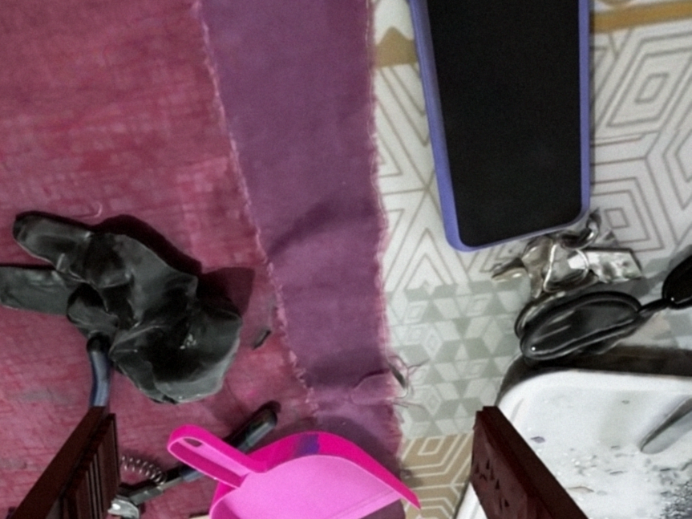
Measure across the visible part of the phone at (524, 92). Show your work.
Real span ≈ 8.0 cm
Edges: (423, 93), (589, 92)
Span in pixels = √((589 − 423)² + (93 − 92)²) = 166 px
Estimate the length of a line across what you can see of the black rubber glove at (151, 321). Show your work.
Real span ≈ 14.0 cm
Edges: (13, 238), (228, 368)
Span in pixels = √((228 − 13)² + (368 − 238)²) = 251 px
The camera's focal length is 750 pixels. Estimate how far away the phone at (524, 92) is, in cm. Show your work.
Depth = focal length × real span / span in pixels = 750 × 8.0 / 166 = 36.1 cm
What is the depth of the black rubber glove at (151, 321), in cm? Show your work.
Depth = focal length × real span / span in pixels = 750 × 14.0 / 251 = 41.8 cm
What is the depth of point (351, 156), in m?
0.392
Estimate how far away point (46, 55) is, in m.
0.358
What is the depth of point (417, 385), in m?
0.500
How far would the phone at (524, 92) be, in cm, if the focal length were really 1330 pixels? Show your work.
Depth = focal length × real span / span in pixels = 1330 × 8.0 / 166 = 64.1 cm
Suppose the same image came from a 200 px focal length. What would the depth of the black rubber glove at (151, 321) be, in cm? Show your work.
Depth = focal length × real span / span in pixels = 200 × 14.0 / 251 = 11.2 cm
